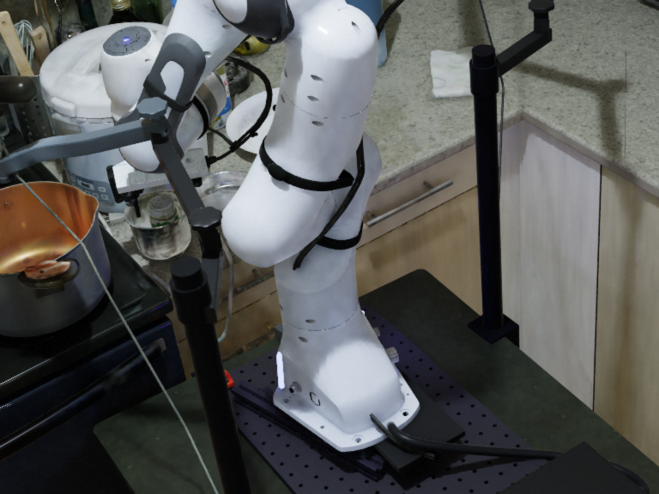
Input: How much more remote from the camera is the surface at (439,223) than the surface at (299,186)?
Output: 0.86 m
Input: What's the distance from my viewpoint to the surface at (223,463)?
Output: 1.41 m
Input: Do you think the surface at (650,426) or the surface at (397,376) is closer to the camera?
Output: the surface at (397,376)
